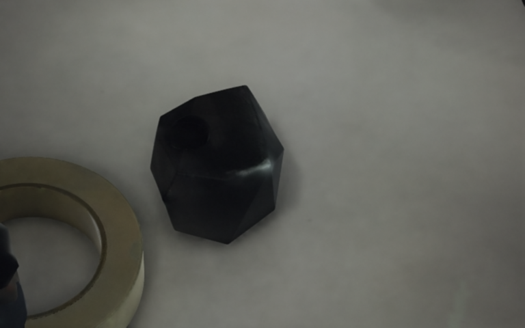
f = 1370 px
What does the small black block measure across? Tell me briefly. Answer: 69 millimeters
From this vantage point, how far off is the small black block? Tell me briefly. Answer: 665 millimeters from the camera.
